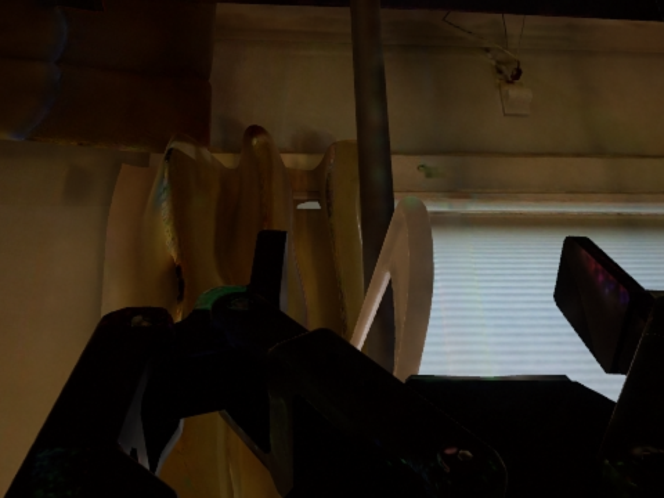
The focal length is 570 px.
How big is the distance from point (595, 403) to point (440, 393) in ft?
0.09

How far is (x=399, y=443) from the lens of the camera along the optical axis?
7.7 cm

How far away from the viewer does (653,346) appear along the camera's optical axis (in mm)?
99

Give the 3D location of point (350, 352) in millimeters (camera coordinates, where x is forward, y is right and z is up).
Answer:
(94, 3, -17)

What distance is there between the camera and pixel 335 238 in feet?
3.84

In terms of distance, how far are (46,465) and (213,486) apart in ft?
3.06

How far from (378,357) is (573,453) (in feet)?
0.84

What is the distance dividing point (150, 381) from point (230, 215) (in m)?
1.25

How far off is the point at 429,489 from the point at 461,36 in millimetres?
1914

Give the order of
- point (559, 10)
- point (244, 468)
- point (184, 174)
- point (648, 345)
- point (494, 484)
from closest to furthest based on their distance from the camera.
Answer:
point (494, 484)
point (648, 345)
point (244, 468)
point (184, 174)
point (559, 10)

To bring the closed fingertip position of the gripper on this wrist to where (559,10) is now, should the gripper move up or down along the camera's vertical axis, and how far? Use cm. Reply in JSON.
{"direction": "up", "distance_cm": 54.4}

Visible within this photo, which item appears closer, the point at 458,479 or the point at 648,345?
the point at 458,479

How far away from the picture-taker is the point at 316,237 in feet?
4.50

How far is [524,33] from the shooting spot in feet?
5.99

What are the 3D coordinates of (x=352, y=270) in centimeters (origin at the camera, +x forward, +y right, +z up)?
(113.4, 4.0, -4.3)

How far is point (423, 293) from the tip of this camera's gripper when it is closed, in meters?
0.02

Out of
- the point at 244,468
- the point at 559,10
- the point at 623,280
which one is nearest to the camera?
the point at 623,280

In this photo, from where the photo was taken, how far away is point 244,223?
1259 mm

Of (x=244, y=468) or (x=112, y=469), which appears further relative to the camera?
(x=244, y=468)

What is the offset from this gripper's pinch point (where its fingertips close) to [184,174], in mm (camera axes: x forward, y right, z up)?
(1024, -333, 154)

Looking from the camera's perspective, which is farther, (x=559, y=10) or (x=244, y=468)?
(x=559, y=10)

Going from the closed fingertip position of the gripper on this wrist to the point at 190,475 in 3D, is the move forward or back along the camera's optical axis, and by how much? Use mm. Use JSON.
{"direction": "forward", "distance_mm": 755}

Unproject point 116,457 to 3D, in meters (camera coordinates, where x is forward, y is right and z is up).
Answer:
(0.080, -0.030, -0.029)

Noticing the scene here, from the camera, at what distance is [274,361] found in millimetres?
96

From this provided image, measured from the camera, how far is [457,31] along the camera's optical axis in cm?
181.7

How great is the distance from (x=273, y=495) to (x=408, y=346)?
922mm

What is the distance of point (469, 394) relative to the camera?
9.7cm
